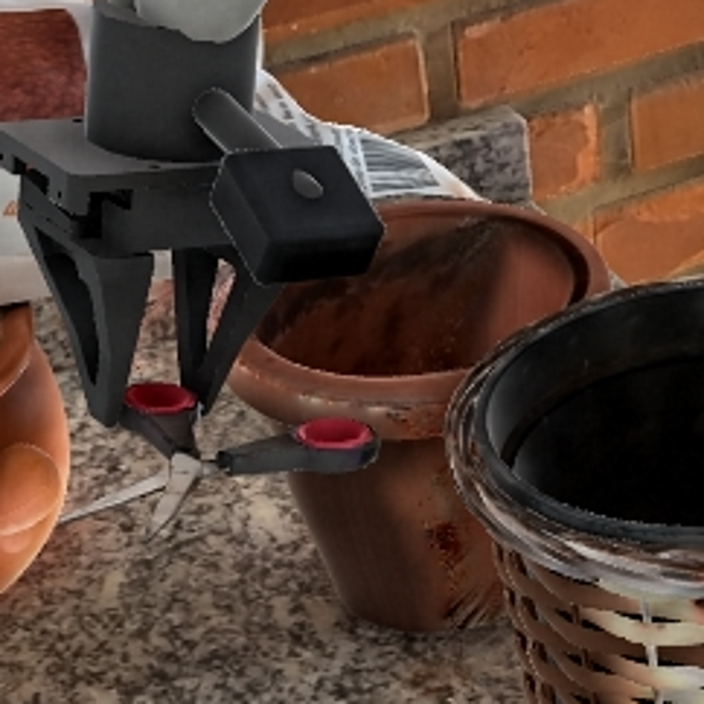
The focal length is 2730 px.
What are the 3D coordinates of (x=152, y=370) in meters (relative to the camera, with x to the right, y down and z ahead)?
(-0.106, 0.010, 1.456)

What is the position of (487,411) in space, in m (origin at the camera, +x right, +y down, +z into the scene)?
(0.053, 0.023, 1.063)

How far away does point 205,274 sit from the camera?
979mm

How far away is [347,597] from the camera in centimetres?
123.2

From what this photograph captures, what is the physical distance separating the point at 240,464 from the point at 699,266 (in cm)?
77.5

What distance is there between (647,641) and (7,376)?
339mm

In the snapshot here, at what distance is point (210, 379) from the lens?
964mm

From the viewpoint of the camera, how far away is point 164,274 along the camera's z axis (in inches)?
49.51

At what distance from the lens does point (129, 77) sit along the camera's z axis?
2.961 feet

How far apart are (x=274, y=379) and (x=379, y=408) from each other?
0.160 feet

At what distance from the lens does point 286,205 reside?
0.85 meters

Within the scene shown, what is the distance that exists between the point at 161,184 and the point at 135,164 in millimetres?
11

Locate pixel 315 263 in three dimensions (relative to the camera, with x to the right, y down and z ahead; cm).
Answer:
(-1.1, -2.8, 85.4)

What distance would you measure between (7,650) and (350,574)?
16.4 cm

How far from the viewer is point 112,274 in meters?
0.90

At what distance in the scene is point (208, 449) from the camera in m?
1.38

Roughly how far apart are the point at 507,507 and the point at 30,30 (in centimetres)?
35.0

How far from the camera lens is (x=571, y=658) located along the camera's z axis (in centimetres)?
106.1
